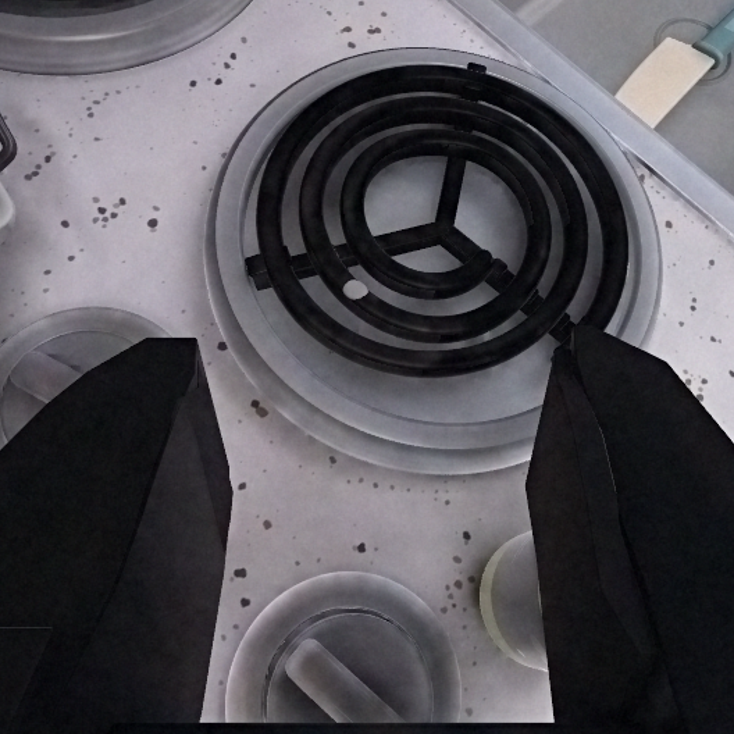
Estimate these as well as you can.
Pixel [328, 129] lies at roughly 21.5 centimetres from the camera.
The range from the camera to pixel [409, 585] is 18.3 centimetres.
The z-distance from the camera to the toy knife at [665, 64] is 32.5 centimetres.
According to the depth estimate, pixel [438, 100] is 20.7 centimetres from the camera.
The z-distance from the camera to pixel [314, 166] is 19.6 centimetres.
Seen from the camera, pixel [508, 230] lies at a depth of 20.9 centimetres.
